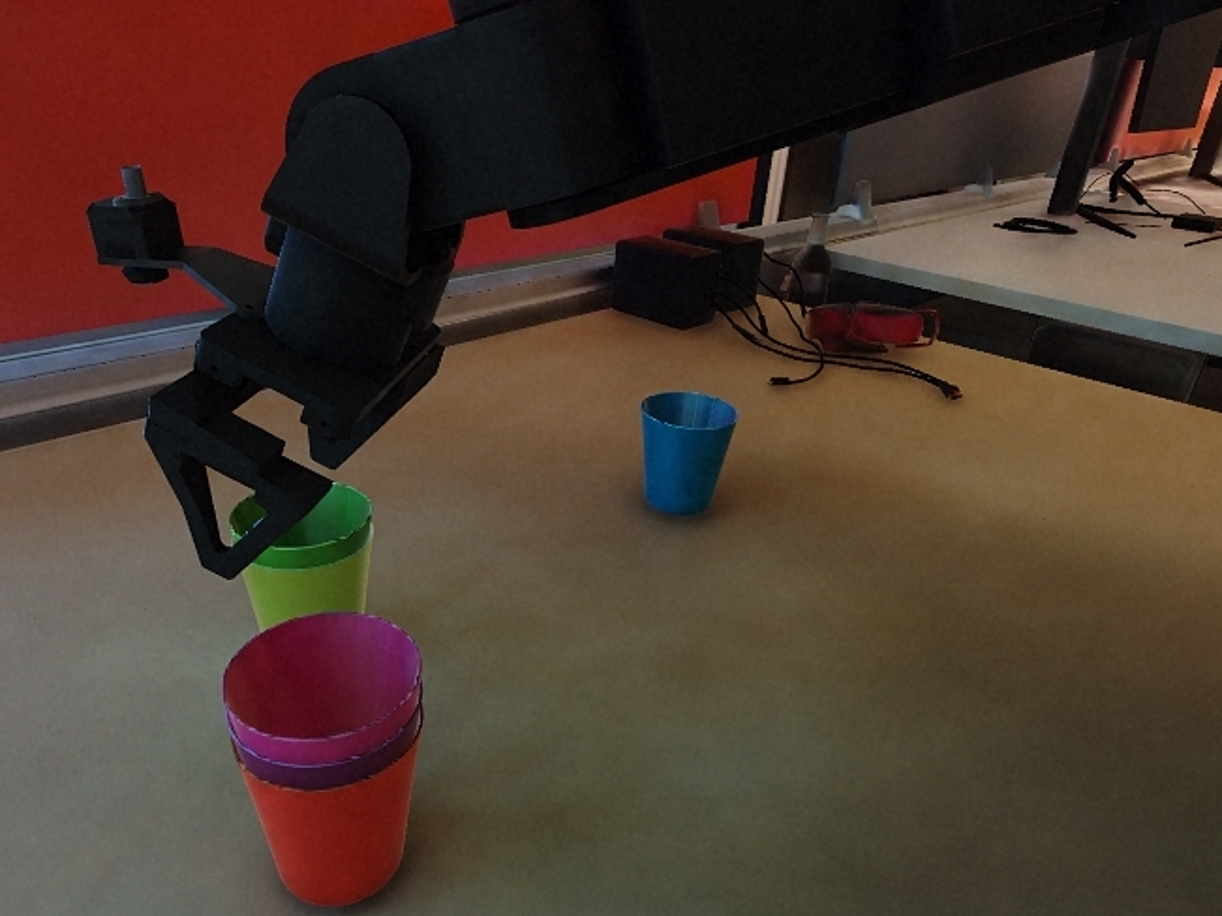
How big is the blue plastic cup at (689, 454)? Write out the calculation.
True size ≈ 10.6 cm
Edge pixels: (689, 392), (689, 516)
Size in pixels = 516 − 392 = 124 px
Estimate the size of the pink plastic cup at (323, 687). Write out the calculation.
True size ≈ 7.8 cm
Edge pixels: (221, 687), (418, 687)
Size in pixels = 418 − 221 = 197 px
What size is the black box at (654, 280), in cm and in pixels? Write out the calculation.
True size ≈ 14.9 cm
Edge pixels: (614, 275), (718, 289)
Size in pixels = √((718 − 614)² + (289 − 275)²) = 105 px
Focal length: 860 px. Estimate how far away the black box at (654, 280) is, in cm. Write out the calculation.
Depth = focal length × true size ÷ size in pixels = 860 × 14.9 ÷ 105 = 122.0 cm
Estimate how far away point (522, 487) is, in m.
0.74
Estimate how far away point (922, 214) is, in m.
1.95
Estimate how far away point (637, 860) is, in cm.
40.8
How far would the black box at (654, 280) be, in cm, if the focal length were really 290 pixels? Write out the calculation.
Depth = focal length × true size ÷ size in pixels = 290 × 14.9 ÷ 105 = 41.2 cm
